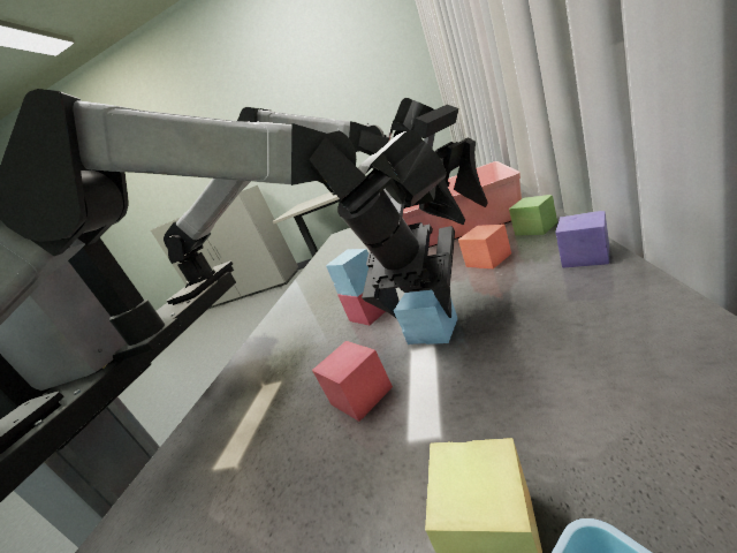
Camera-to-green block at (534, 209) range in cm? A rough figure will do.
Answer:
63 cm.
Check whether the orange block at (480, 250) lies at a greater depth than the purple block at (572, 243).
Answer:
Yes.
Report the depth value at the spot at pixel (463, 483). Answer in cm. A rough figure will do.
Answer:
21 cm.
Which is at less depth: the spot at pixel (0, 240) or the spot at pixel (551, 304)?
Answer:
The spot at pixel (0, 240).
